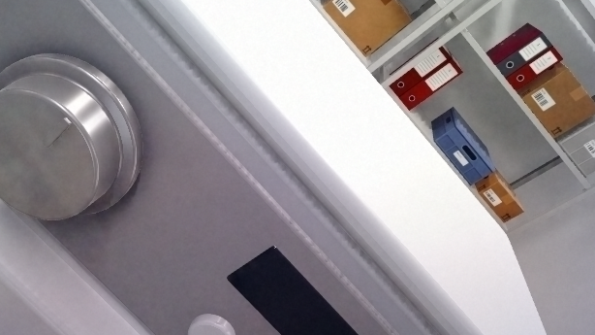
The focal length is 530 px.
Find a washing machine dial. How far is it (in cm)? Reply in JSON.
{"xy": [87, 151], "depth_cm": 13.6}
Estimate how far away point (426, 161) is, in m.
0.240
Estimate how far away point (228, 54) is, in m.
0.138
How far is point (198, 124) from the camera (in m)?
0.146
